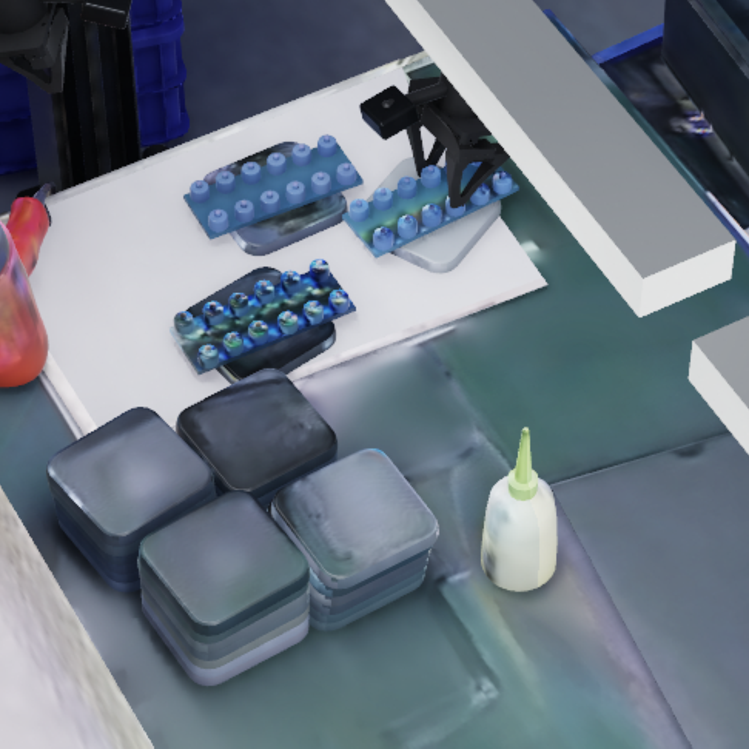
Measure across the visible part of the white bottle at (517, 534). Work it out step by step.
True size ≈ 6.5 cm
Opposite edges: (482, 534), (556, 534)
Size in pixels = 556 - 482 = 74 px
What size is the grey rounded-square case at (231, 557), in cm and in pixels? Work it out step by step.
True size ≈ 11.8 cm
Opposite edges: (165, 595), (281, 530)
Size in pixels = √((281 - 165)² + (595 - 530)²) = 133 px
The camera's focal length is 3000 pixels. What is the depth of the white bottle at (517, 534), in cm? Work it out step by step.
Depth = focal length × true size / size in pixels = 3000 × 6.5 / 74 = 263.5 cm
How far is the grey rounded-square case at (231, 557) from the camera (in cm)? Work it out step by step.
Depth = focal length × true size / size in pixels = 3000 × 11.8 / 133 = 266.2 cm
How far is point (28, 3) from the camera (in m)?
2.721
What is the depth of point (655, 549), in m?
2.715
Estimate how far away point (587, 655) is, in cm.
264.2
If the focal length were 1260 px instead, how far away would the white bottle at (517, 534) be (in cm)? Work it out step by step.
Depth = focal length × true size / size in pixels = 1260 × 6.5 / 74 = 110.7 cm
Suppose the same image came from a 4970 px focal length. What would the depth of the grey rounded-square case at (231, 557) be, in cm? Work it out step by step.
Depth = focal length × true size / size in pixels = 4970 × 11.8 / 133 = 440.9 cm
